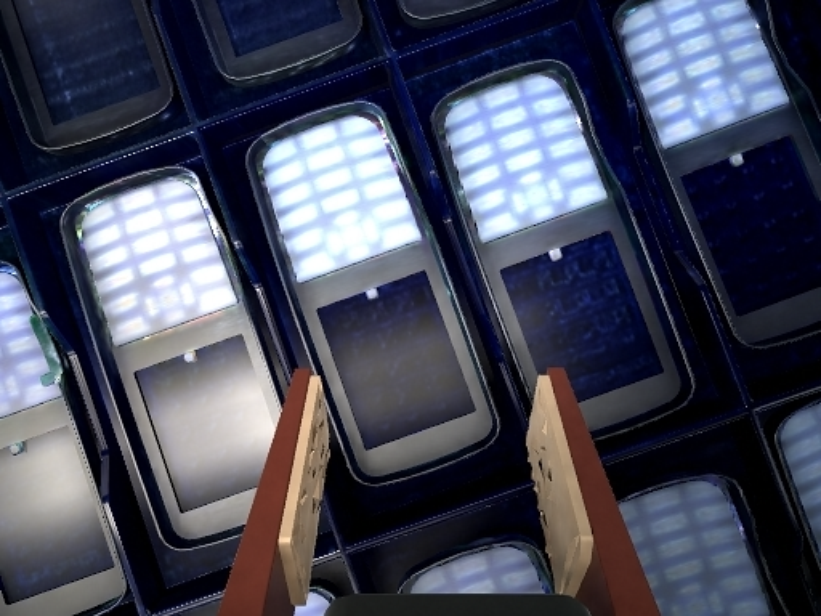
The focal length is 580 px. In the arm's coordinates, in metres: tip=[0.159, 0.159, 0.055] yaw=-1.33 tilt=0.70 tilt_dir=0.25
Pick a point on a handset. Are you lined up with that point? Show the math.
Handset: pixel (125, 114)
Going straight down, the gripper lands at: (424, 384)
Error right in the picture ~ -0.100 m
Error up in the picture ~ 0.091 m
Picture right, in the arm's axes = (cos(yaw), sin(yaw)) = (cos(-1.33), sin(-1.33)) = (0.238, -0.971)
Picture up, in the arm's axes = (-sin(yaw), cos(yaw)) = (0.971, 0.238)
Move = error right * picture right + error up * picture up = -0.100 * (0.238, -0.971) + 0.091 * (0.971, 0.238) = (0.065, 0.119) m
Target = tip + move = (0.159, 0.159) + (0.065, 0.119) = (0.224, 0.278) m
Length of the move = sqrt(0.065**2 + 0.119**2) = 0.136 m
Lined up (within 0.02 m)? 0.136 >= 0.02, so no
